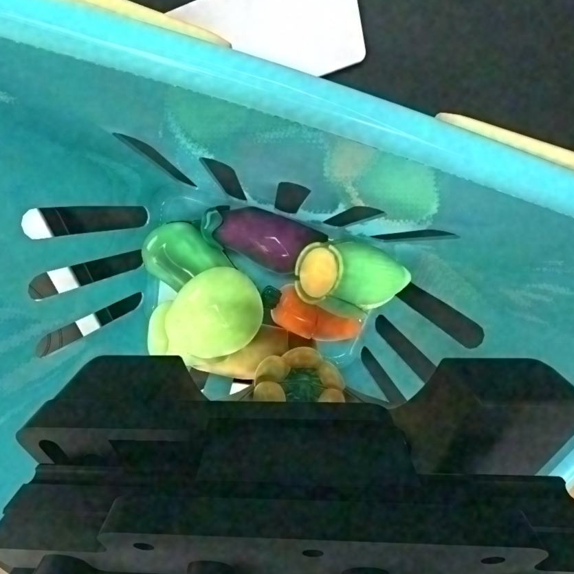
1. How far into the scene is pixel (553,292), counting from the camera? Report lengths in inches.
roughly 4 in
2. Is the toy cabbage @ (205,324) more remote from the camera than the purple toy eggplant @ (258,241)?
nope
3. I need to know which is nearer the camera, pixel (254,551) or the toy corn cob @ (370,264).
pixel (254,551)
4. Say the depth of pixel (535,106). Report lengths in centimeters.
roughly 16 cm
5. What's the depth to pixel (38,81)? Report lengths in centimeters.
roughly 6 cm
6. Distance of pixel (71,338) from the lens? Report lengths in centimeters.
roughly 17 cm
